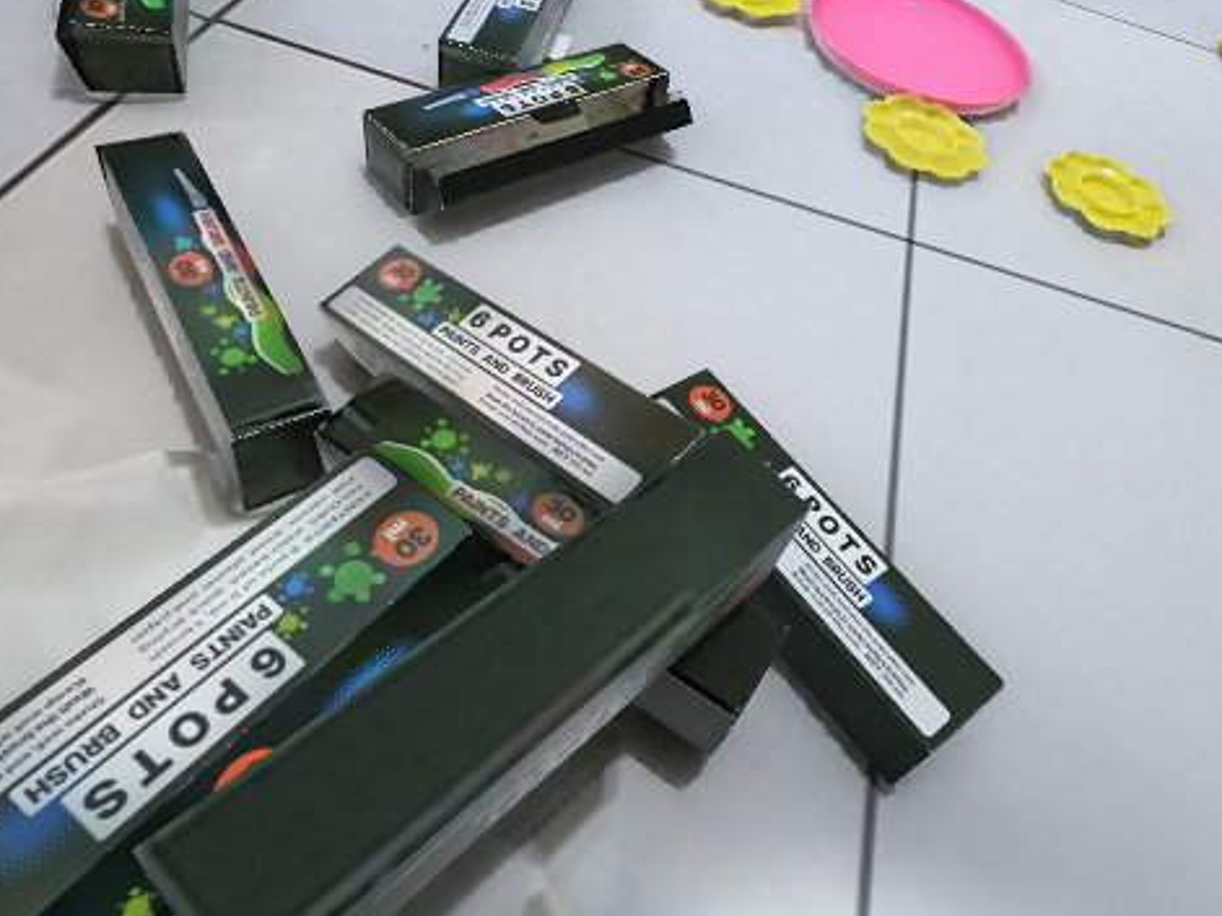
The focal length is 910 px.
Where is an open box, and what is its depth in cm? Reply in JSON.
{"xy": [444, 128], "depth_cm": 42.0}
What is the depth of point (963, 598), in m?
0.36
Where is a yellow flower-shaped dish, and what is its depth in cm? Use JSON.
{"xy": [963, 146], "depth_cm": 57.2}
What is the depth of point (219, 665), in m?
0.21
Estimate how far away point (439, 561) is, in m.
0.24
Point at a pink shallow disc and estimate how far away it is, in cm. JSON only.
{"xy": [857, 24], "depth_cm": 65.6}
